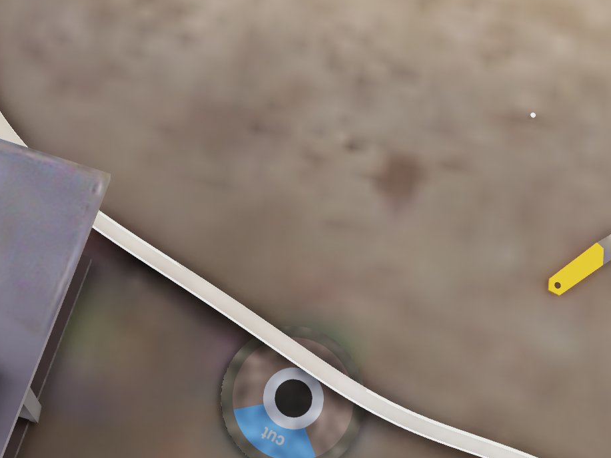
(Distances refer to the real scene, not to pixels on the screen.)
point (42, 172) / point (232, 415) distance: 6 inches.
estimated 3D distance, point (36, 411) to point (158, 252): 4 inches.
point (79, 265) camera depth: 20 inches.
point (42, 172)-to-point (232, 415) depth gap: 3 inches.
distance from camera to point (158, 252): 20 inches.
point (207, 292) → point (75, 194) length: 4 inches.
